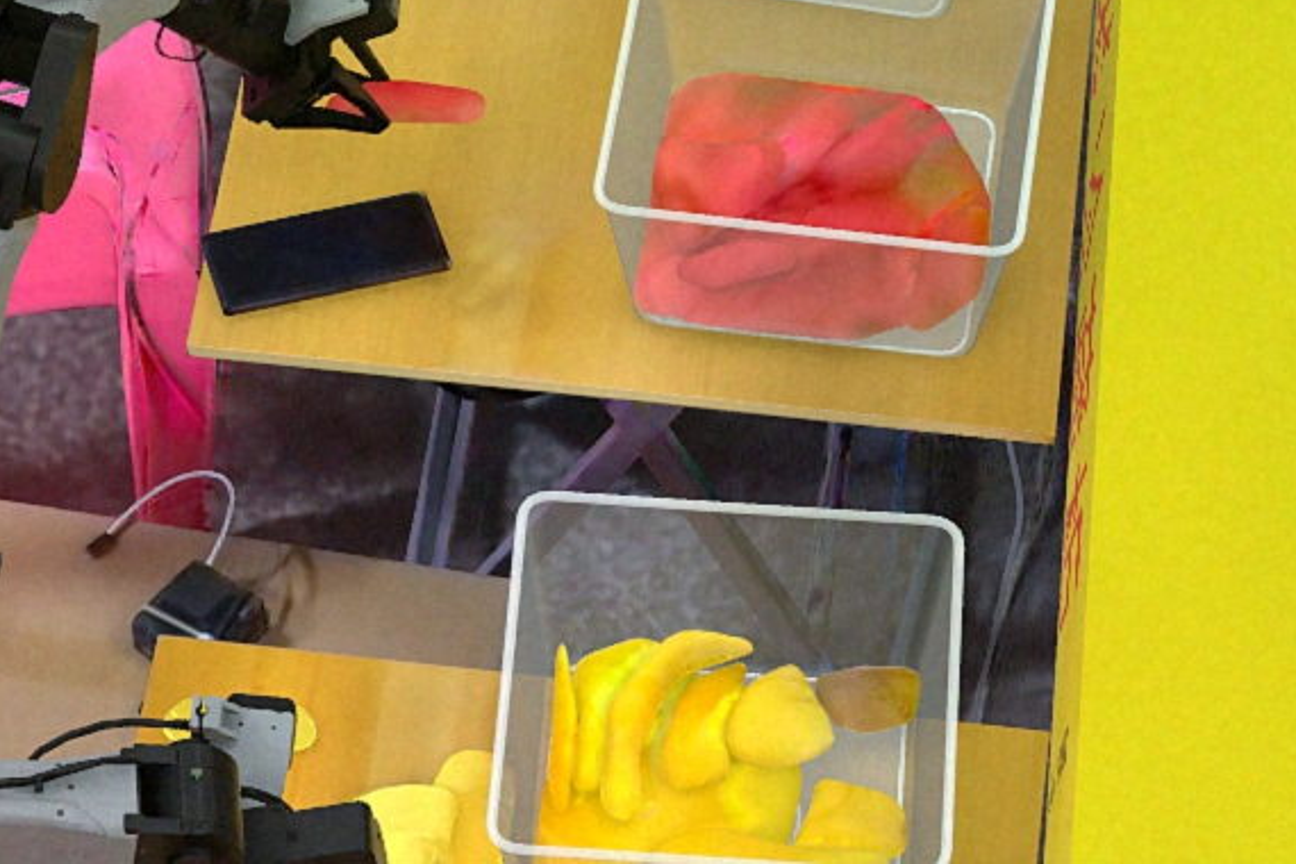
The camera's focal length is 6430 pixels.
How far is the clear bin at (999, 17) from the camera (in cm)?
441.7
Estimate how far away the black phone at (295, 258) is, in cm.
451.8
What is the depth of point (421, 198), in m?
4.518
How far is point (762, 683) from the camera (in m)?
4.269
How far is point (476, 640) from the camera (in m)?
4.733
